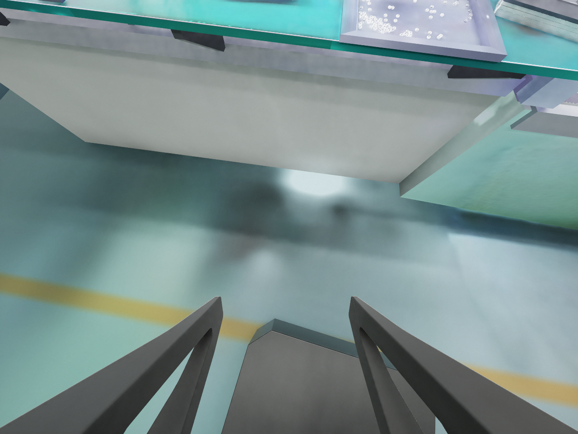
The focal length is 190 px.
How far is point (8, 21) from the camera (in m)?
0.56
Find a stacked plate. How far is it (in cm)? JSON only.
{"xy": [537, 18], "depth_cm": 34.0}
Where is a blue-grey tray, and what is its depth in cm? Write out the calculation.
Pixel: (485, 38)
Edge pixels: (341, 12), (500, 32)
Apparent size = sqrt((500 - 341)^2 + (32 - 12)^2) = 160 px
True size ≈ 27.9 cm
Distance from the camera = focal length * true size / apparent size = 190 * 27.9 / 160 = 33.1 cm
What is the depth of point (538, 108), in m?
0.50
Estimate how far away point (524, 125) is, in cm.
53.5
